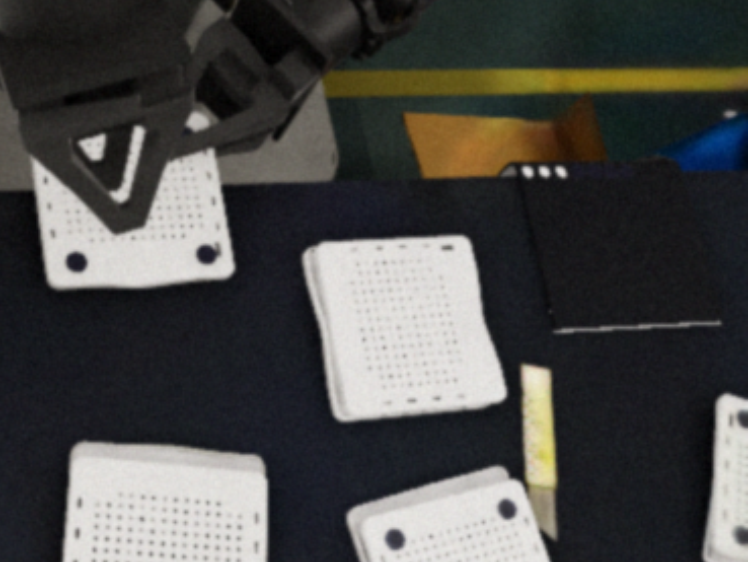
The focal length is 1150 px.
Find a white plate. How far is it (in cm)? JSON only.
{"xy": [337, 412], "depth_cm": 64.1}
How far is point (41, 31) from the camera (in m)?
0.409
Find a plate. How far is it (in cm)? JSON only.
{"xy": [469, 374], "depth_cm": 66.7}
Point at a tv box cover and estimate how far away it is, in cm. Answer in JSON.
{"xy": [367, 512], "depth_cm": 63.2}
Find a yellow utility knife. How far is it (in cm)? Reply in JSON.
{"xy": [540, 410], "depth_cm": 68.6}
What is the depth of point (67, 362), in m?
0.612
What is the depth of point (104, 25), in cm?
41.2
